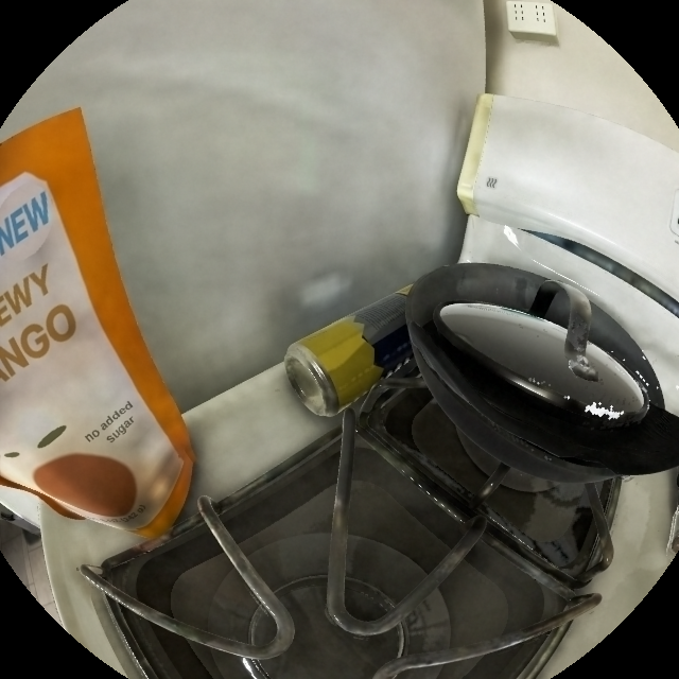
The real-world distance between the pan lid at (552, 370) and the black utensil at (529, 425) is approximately 4cm.
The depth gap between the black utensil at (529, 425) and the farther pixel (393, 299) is 13cm.
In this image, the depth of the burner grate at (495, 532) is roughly 12cm.
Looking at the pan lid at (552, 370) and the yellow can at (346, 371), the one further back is the yellow can.
